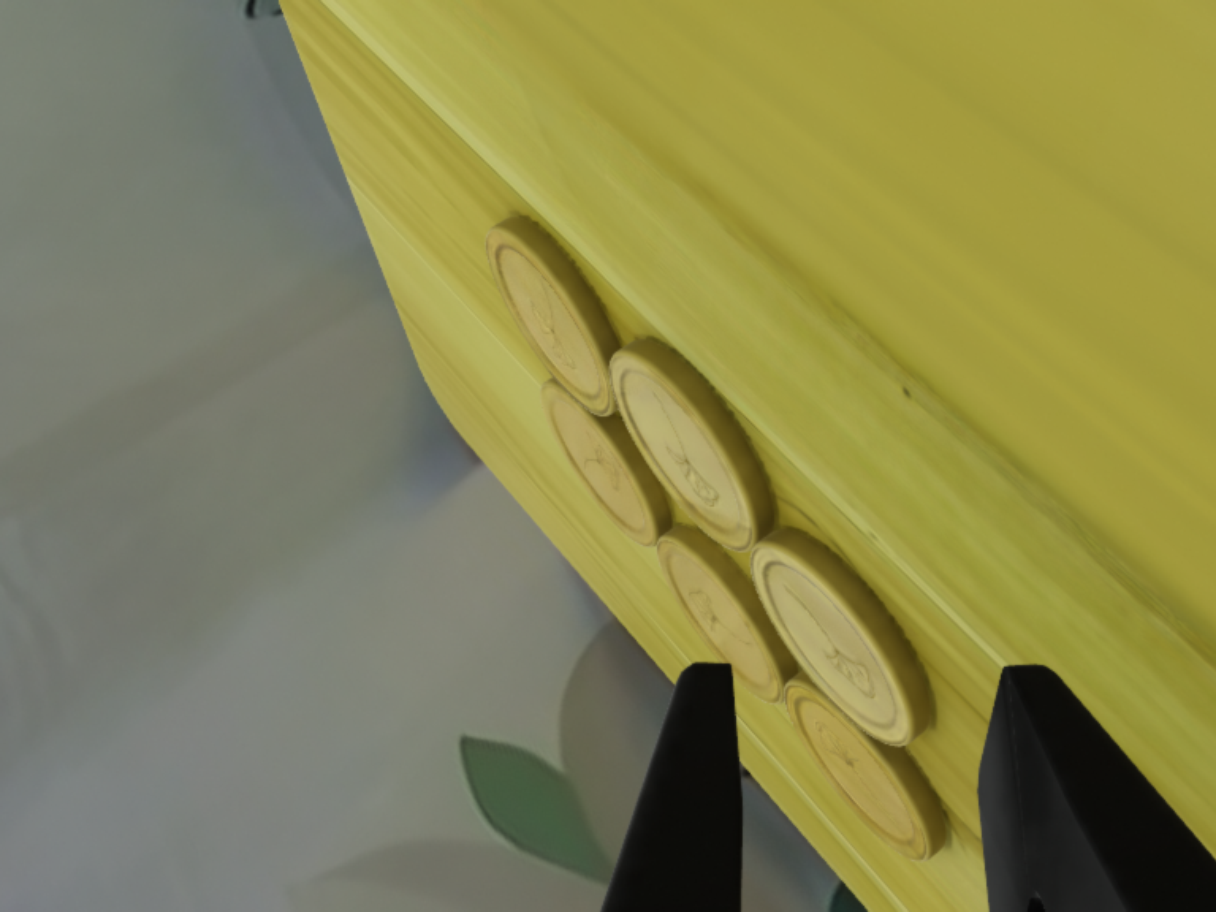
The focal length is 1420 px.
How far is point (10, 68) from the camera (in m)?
0.60
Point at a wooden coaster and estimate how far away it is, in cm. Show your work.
Location: (909, 806)
Edge pixels: (785, 687), (943, 845)
Size in pixels = √((943 − 785)² + (845 − 687)²) = 223 px
Real size ≈ 7.8 cm
Distance = focal length × real size ÷ size in pixels = 1420 × 7.8 ÷ 223 = 49.7 cm
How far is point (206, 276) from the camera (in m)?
0.74
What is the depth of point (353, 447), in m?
0.84
